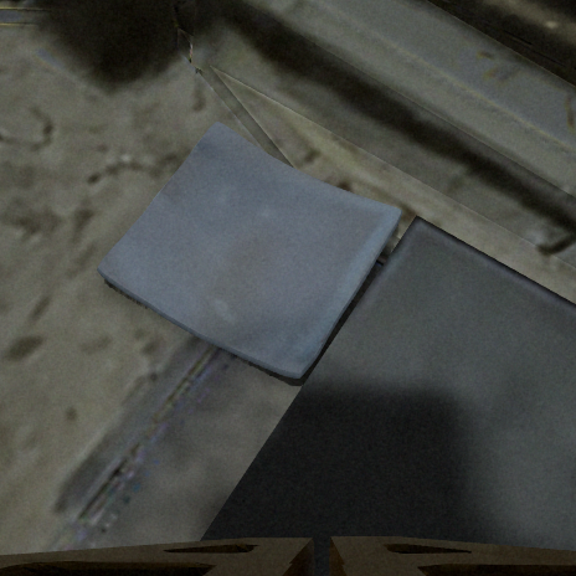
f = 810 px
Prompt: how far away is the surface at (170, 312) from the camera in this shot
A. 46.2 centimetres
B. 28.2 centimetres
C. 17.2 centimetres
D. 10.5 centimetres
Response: B.

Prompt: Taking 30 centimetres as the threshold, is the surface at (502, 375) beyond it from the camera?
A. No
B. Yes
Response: A.

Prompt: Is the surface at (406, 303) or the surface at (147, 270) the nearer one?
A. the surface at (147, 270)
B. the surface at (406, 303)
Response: B.

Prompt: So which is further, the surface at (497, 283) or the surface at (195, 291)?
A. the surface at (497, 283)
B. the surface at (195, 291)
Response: B.

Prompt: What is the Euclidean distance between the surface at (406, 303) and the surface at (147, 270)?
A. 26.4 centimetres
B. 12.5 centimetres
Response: B.

